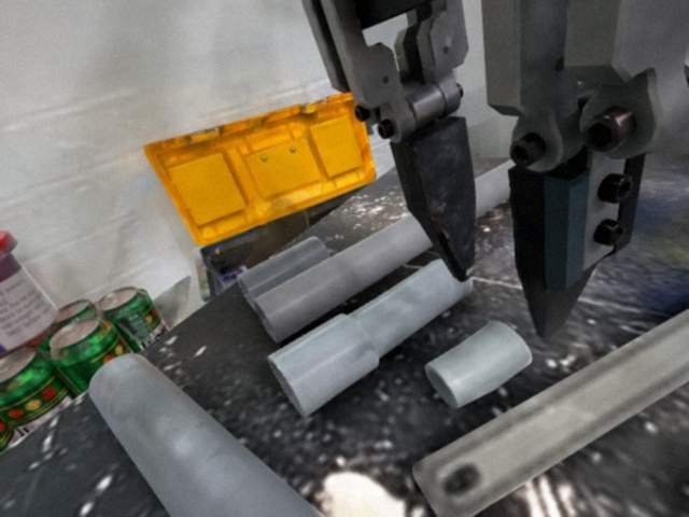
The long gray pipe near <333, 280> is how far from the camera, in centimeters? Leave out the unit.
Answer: 17.8
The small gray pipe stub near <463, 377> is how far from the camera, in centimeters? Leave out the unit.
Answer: 11.8
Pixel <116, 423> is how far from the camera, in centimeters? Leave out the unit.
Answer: 12.5
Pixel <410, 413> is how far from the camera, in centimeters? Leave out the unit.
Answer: 12.7
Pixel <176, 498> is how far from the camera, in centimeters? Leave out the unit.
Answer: 9.6
